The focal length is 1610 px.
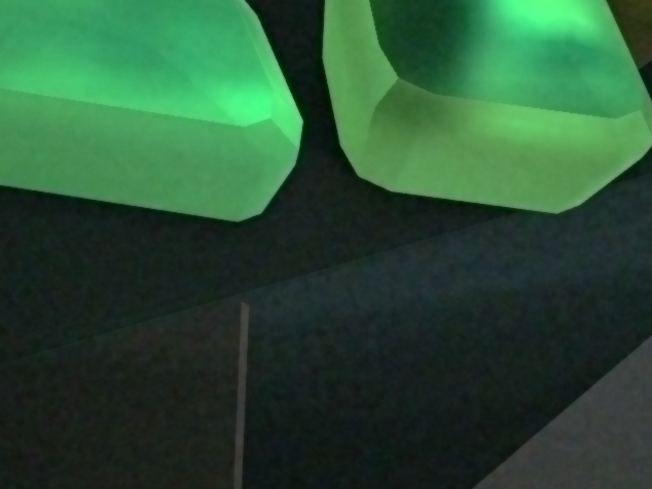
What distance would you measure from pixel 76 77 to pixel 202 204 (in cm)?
4.0

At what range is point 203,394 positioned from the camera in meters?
0.260

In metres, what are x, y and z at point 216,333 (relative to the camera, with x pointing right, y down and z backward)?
(-0.018, 0.014, -0.264)

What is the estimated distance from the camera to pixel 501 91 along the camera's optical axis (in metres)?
0.234

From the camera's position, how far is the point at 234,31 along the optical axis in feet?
0.761

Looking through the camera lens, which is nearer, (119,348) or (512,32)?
(512,32)

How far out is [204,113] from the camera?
228mm

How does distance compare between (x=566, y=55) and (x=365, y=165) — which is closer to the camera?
(x=566, y=55)

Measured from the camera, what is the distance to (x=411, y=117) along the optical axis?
23.8cm

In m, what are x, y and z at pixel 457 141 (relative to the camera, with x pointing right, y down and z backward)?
(0.020, -0.015, -0.242)

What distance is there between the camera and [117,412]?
25.8cm

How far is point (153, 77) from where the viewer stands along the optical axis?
0.740 feet

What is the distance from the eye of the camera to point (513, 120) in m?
0.237

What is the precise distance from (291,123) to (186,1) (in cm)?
2.3

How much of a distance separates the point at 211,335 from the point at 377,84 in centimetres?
5.3

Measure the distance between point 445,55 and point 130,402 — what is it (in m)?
0.076
